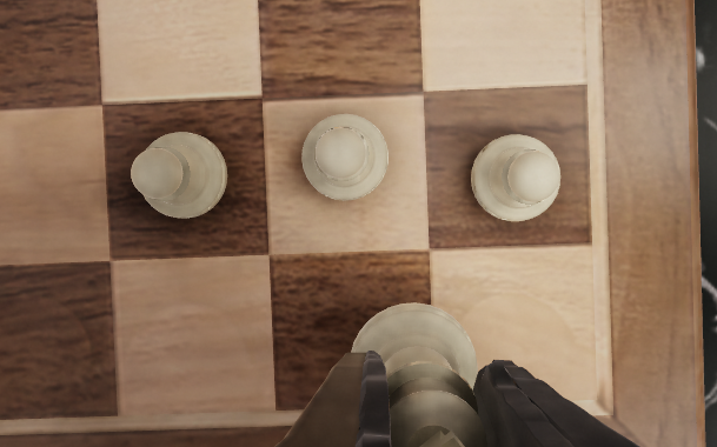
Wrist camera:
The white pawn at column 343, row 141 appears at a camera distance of 13.5 cm.
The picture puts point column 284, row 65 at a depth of 16.0 cm.
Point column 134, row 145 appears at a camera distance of 16.1 cm.
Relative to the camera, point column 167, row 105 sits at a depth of 16.0 cm.
